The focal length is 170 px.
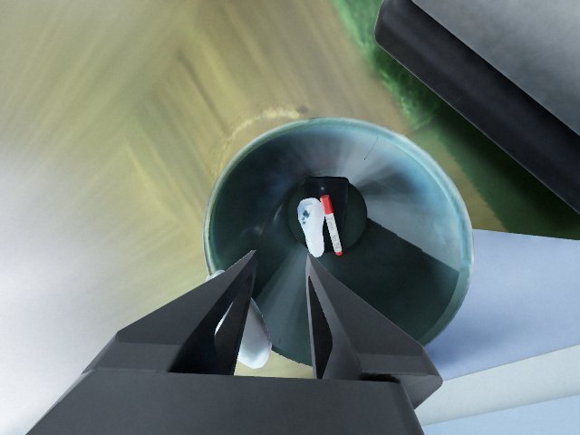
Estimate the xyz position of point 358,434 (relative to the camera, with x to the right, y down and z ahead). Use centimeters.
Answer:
(1.2, 3.8, 3.0)

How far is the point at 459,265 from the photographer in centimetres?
12.9

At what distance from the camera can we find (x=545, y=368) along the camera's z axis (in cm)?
9.0

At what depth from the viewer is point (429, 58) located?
0.233m

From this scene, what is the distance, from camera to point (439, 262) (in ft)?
0.497

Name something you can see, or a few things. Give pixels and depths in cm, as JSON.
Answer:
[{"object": "black phone", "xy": [313, 187], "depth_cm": 34.4}, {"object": "white game controller", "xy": [307, 217], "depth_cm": 31.7}]

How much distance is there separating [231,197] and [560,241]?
37.1 cm

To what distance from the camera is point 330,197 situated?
343mm

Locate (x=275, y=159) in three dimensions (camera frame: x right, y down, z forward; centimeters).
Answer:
(-1.7, -6.7, 19.4)

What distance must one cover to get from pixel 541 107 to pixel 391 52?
204 mm

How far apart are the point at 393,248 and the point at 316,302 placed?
19.2 cm

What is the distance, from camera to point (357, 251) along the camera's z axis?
0.347 m

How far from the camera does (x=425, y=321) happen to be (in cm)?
15.0

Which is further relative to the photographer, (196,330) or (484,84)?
(484,84)

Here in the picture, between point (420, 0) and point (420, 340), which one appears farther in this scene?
point (420, 0)

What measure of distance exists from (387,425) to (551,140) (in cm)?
38.3

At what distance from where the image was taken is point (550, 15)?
145 millimetres

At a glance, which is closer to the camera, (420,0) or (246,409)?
(246,409)
